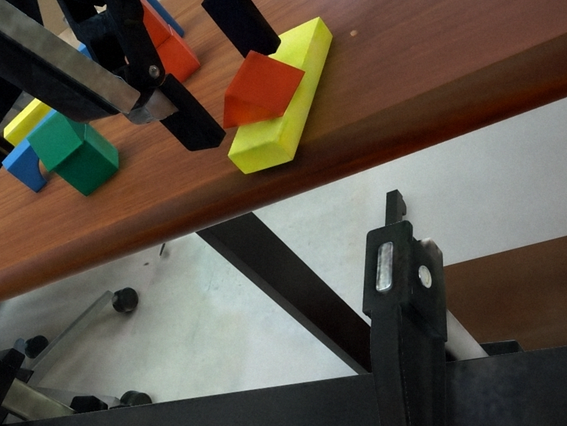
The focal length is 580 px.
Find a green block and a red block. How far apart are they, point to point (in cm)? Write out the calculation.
Green block: pixel (57, 148), depth: about 36.1 cm
Red block: pixel (252, 96), depth: about 26.2 cm
Gap in the image plane: about 12.4 cm
Depth gap = 36.1 - 26.2 = 9.9 cm
Total distance = sqrt(gap in the image plane^2 + depth gap^2) = sqrt(12.4^2 + 9.9^2) = 15.9 cm
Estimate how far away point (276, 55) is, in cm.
30.5
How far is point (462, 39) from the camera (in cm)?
24.0
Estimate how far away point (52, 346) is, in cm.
153.8
